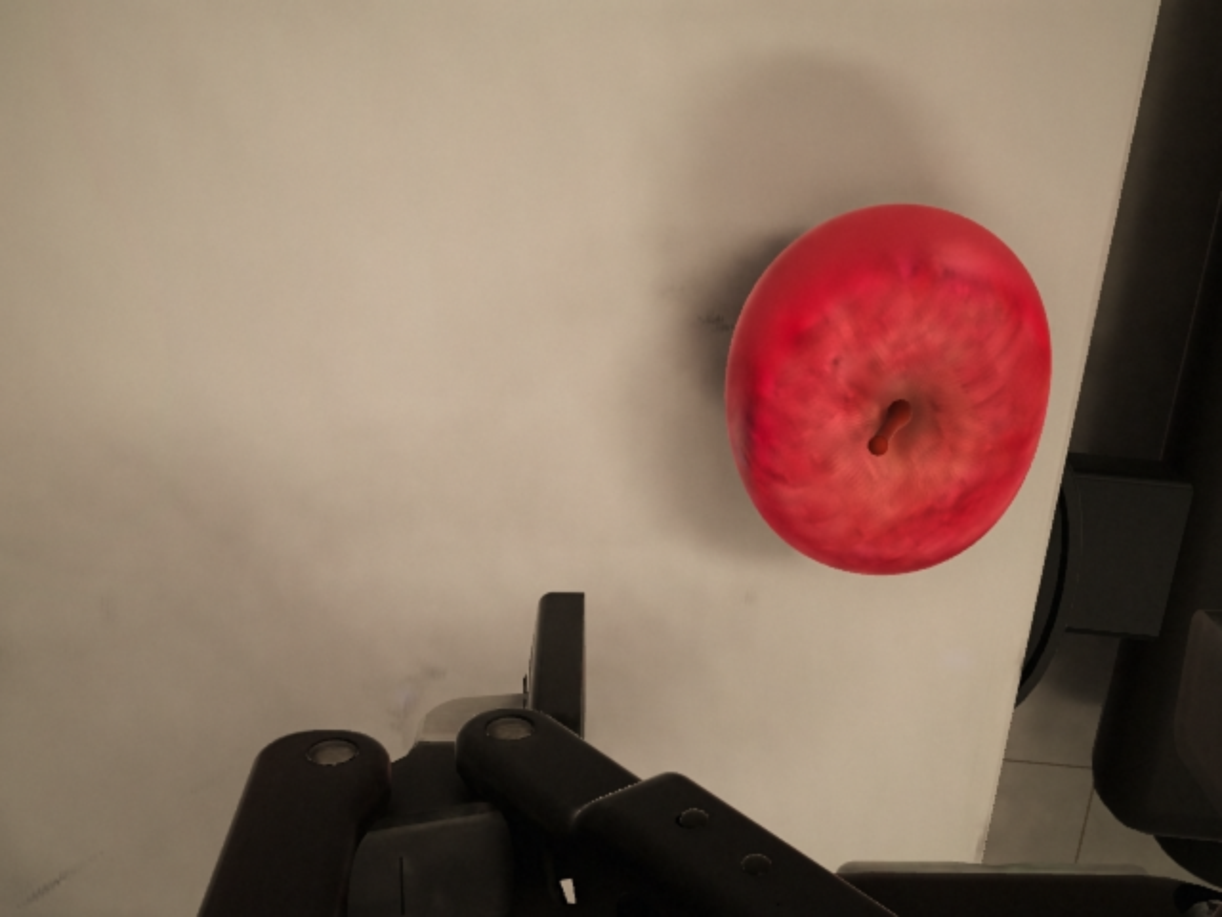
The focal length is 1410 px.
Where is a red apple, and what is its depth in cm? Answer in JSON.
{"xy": [827, 381], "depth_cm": 27.1}
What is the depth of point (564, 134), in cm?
32.0
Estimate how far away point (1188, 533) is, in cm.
79.0
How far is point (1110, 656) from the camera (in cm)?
94.8
